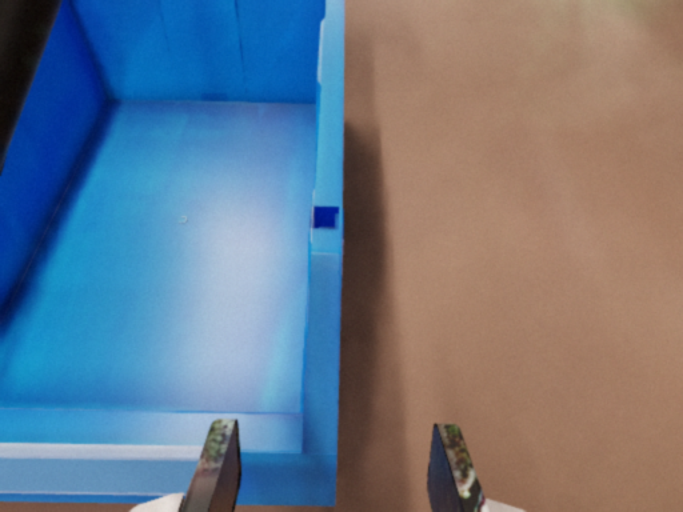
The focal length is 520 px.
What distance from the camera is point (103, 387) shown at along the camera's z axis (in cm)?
31.9

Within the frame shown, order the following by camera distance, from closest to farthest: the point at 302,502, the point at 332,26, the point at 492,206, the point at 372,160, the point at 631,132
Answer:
the point at 302,502, the point at 332,26, the point at 492,206, the point at 372,160, the point at 631,132

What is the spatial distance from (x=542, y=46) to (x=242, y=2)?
1.167ft

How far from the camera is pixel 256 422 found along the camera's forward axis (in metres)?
0.230

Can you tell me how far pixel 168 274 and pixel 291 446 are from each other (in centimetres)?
19.6

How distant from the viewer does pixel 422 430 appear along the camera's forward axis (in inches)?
12.31

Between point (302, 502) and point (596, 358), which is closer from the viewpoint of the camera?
point (302, 502)

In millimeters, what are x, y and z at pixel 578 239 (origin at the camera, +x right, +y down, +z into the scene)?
(187, -13, 413)

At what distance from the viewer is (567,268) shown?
394 millimetres

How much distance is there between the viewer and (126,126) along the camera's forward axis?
482 mm

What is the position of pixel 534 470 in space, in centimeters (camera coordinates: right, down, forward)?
(11.0, 12.3, 29.9)

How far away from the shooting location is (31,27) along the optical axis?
42 millimetres

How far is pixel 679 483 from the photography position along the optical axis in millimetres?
297

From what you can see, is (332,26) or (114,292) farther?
(114,292)

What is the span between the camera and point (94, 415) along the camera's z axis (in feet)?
0.754

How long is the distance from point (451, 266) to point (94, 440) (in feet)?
0.865

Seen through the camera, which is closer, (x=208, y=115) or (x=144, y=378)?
(x=144, y=378)

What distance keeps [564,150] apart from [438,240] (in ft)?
0.570

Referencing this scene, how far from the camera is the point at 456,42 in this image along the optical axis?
60.4 cm

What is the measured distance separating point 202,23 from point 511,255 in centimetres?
32.5

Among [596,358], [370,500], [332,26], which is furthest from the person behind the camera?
[596,358]

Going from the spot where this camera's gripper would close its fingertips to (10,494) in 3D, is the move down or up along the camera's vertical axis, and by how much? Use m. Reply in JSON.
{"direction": "down", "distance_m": 0.058}

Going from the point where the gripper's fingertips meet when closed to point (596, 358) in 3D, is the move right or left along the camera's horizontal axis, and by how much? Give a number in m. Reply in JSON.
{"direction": "right", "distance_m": 0.172}

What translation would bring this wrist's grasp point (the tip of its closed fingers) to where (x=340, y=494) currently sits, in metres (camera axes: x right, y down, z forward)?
(0.003, 0.079, 0.139)

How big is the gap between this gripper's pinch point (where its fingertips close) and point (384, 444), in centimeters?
17.0

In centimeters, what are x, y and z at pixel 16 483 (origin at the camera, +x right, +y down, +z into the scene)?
(-14.4, 10.1, 23.2)

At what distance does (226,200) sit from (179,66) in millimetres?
154
